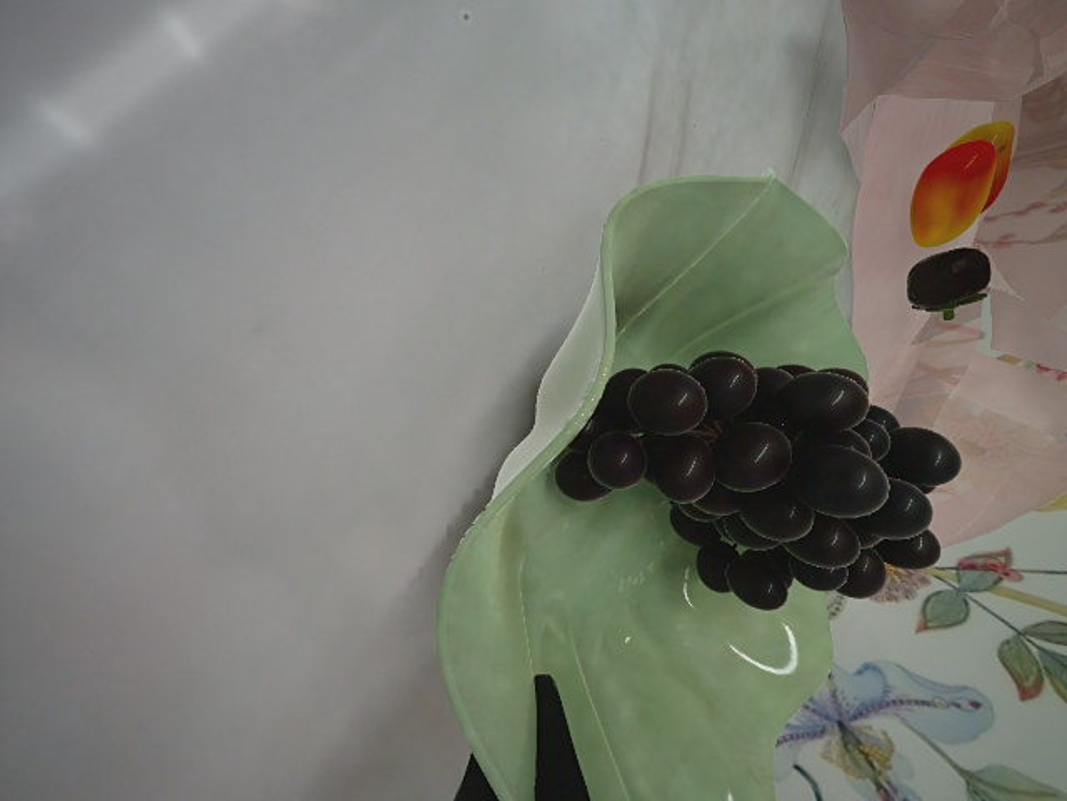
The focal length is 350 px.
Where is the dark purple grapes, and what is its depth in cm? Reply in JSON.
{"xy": [856, 474], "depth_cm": 8.0}
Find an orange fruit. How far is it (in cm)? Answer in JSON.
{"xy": [947, 206], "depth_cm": 29.6}
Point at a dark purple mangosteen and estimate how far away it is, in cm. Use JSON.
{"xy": [941, 277], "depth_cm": 32.7}
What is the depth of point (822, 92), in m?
0.214
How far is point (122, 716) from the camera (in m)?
0.089
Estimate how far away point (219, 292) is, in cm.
8.4
